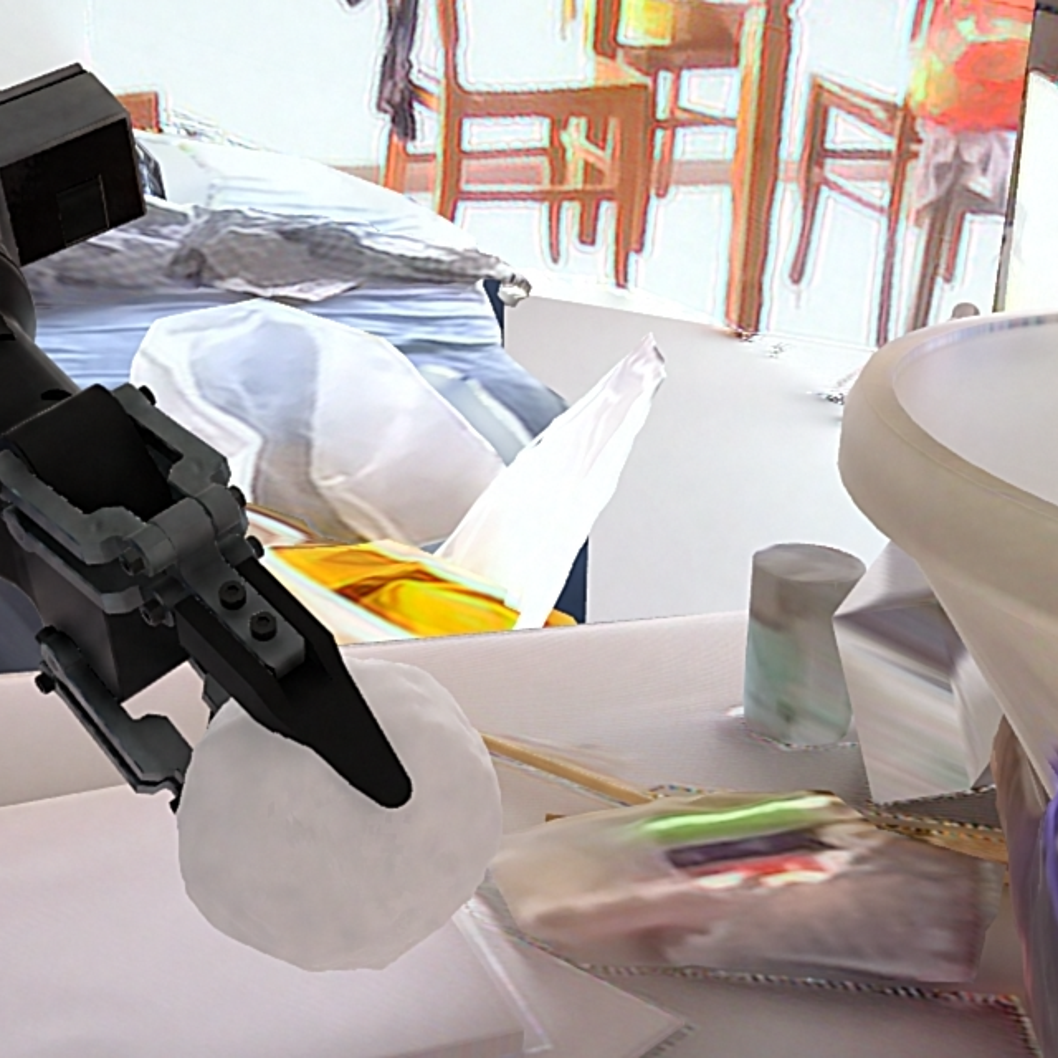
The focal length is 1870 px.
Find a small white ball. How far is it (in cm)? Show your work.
Position in the image: (352, 880)
Edges: (183, 879), (492, 765)
Apparent size = sqrt((492 - 183)**2 + (879 - 765)**2) = 329 px
Physical size ~ 6.7 cm
Depth = focal length * physical size / apparent size = 1870 * 6.7 / 329 = 38.1 cm
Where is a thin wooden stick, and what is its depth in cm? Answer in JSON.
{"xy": [559, 772], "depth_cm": 71.5}
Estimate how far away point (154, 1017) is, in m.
0.538
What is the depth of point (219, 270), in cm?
162.1
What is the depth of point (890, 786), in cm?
71.6
